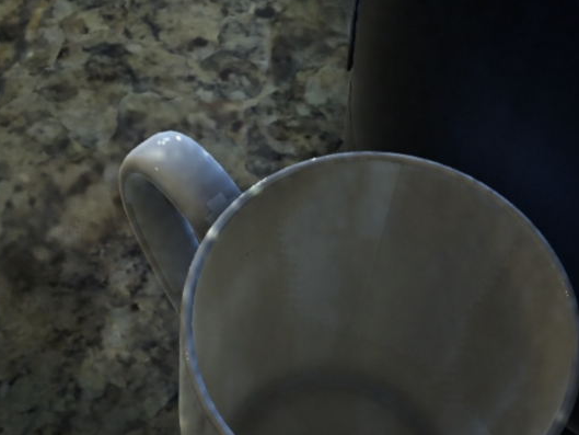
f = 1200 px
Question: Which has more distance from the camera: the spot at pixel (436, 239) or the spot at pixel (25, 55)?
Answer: The spot at pixel (25, 55)

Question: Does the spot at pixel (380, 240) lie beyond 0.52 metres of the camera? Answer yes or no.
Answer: No

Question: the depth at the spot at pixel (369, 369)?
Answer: 0.374 metres

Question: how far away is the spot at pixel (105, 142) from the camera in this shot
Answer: 0.427 metres

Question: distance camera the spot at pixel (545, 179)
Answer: 0.284 metres

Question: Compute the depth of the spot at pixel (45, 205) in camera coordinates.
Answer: 0.412 metres

